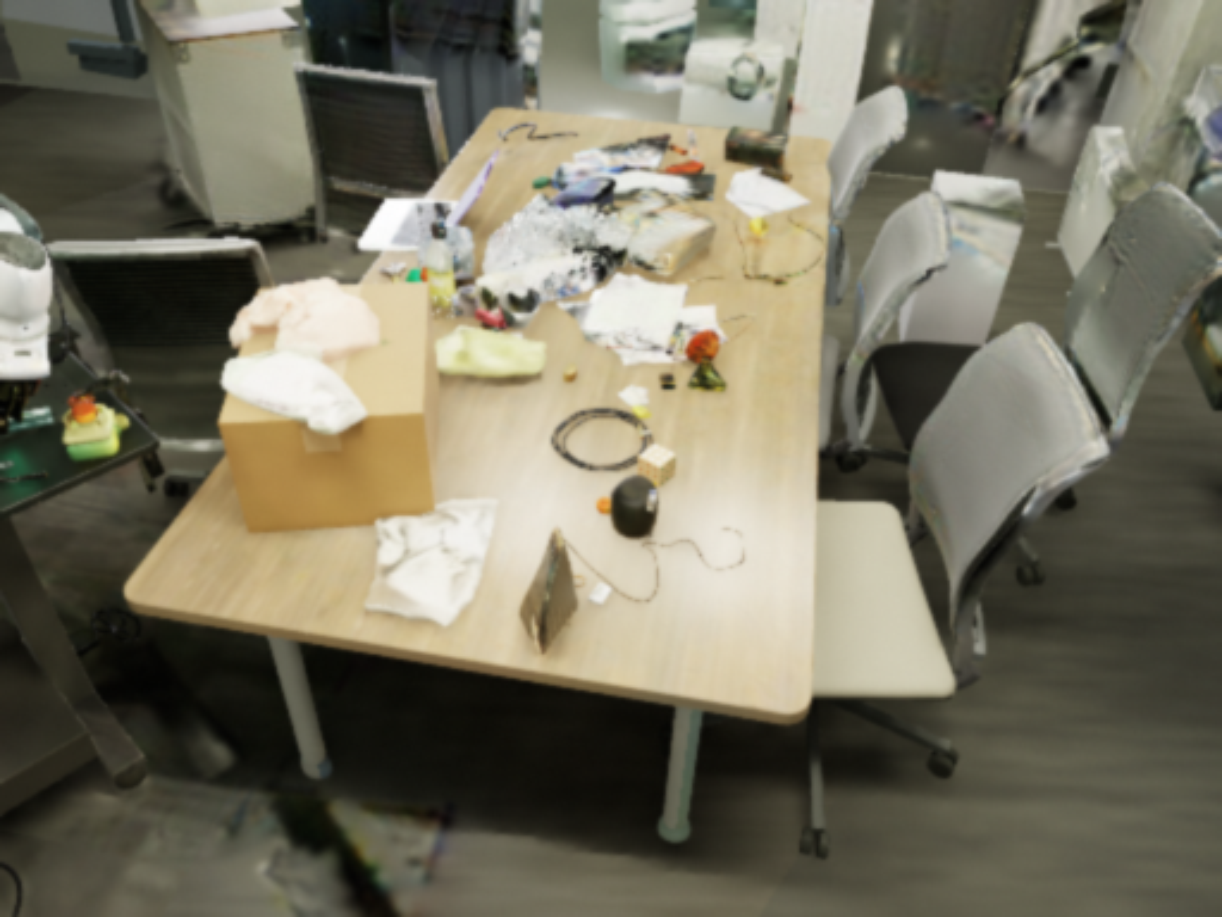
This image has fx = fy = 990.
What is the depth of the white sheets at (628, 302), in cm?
251.8
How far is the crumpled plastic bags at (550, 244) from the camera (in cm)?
262.4
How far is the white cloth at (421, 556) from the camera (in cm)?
181.5
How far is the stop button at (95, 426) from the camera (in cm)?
173.7
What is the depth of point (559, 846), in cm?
217.1
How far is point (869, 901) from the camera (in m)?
2.093
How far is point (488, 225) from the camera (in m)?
2.870
